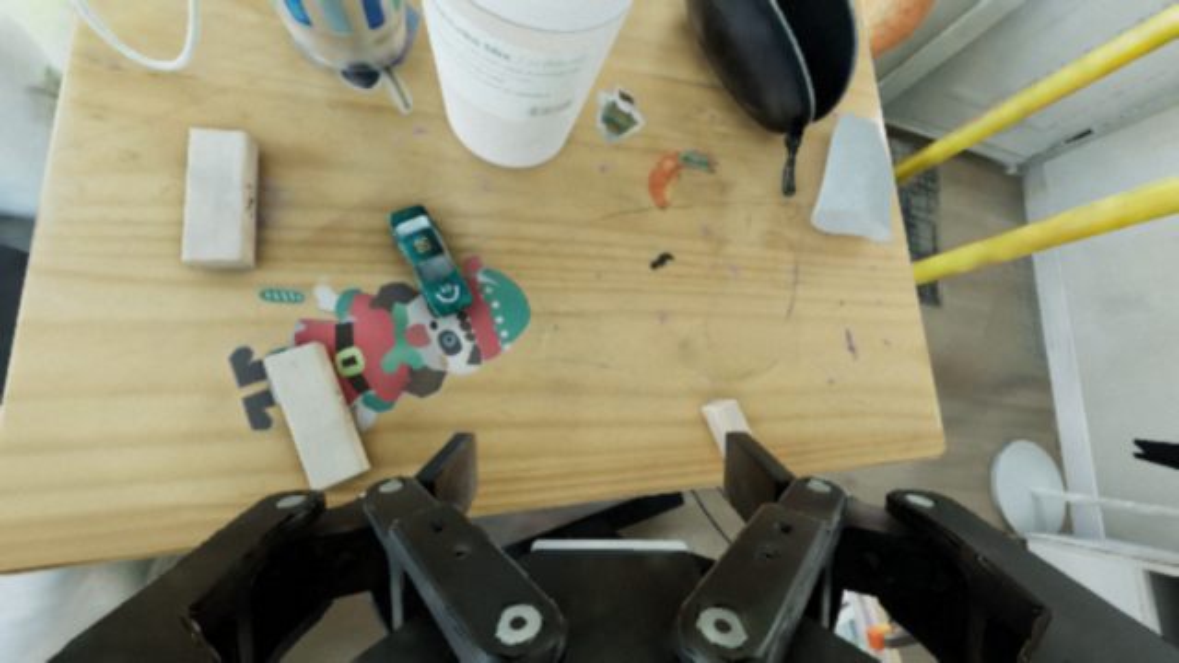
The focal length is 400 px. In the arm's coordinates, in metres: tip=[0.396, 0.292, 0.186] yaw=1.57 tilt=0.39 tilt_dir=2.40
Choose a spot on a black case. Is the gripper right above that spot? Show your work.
Black case: pixel (748, 54)
Going straight down, the gripper lands at: (549, 429)
Gap right in the image ≈ 0.136 m
Gap up in the image ≈ 0.272 m
Image right, in the arm's axes = (cos(yaw), sin(yaw)) = (cos(1.57), sin(1.57)) = (0.001, 1.000)
Image up, in the arm's axes = (-sin(yaw), cos(yaw)) = (-1.000, 0.001)
Move = gap right × image right + gap up × image up = 0.136 × (0.001, 1.000) + 0.272 × (-1.000, 0.001) = (-0.272, 0.136) m
Goal = tip + move = (0.396, 0.292) + (-0.272, 0.136) = (0.124, 0.428) m
Distance to move = √((-0.272)² + 0.136²) = 0.304 m
Lined up (within 0.02 m)? 0.304 ≥ 0.02, so no
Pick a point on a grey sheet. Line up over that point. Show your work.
Grey sheet: pixel (863, 201)
Going straight down, the gripper lands at: (549, 429)
Gap right in the image ≈ 0.254 m
Gap up in the image ≈ 0.182 m
Image right, in the arm's axes = (cos(yaw), sin(yaw)) = (cos(1.57), sin(1.57)) = (0.001, 1.000)
Image up, in the arm's axes = (-sin(yaw), cos(yaw)) = (-1.000, 0.001)
Move = gap right × image right + gap up × image up = 0.254 × (0.001, 1.000) + 0.182 × (-1.000, 0.001) = (-0.182, 0.254) m
Goal = tip + move = (0.396, 0.292) + (-0.182, 0.254) = (0.214, 0.546) m
Distance to move = √((-0.182)² + 0.254²) = 0.312 m
Lined up before the move (within 0.02 m)? 0.312 ≥ 0.02, so no
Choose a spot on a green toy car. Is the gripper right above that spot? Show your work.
Green toy car: pixel (430, 275)
Going straight down, the gripper lands at: (549, 429)
Gap right in the image ≈ -0.076 m
Gap up in the image ≈ 0.091 m
Image right, in the arm's axes = (cos(yaw), sin(yaw)) = (cos(1.57), sin(1.57)) = (0.001, 1.000)
Image up, in the arm's axes = (-sin(yaw), cos(yaw)) = (-1.000, 0.001)
Move = gap right × image right + gap up × image up = -0.076 × (0.001, 1.000) + 0.091 × (-1.000, 0.001) = (-0.091, -0.076) m
Goal = tip + move = (0.396, 0.292) + (-0.091, -0.076) = (0.305, 0.216) m
Distance to move = √((-0.091)² + (-0.076)²) = 0.119 m
Lined up (within 0.02 m)? 0.119 ≥ 0.02, so no
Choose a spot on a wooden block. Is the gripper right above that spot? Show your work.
Wooden block: pixel (218, 166)
Going straight down, the gripper lands at: (549, 429)
Gap right in the image ≈ -0.188 m
Gap up in the image ≈ 0.143 m
Image right, in the arm's axes = (cos(yaw), sin(yaw)) = (cos(1.57), sin(1.57)) = (0.001, 1.000)
Image up, in the arm's axes = (-sin(yaw), cos(yaw)) = (-1.000, 0.001)
Move = gap right × image right + gap up × image up = -0.188 × (0.001, 1.000) + 0.143 × (-1.000, 0.001) = (-0.143, -0.188) m
Goal = tip + move = (0.396, 0.292) + (-0.143, -0.188) = (0.253, 0.104) m
Distance to move = √((-0.143)² + (-0.188)²) = 0.236 m
Lined up (within 0.02 m)? 0.236 ≥ 0.02, so no
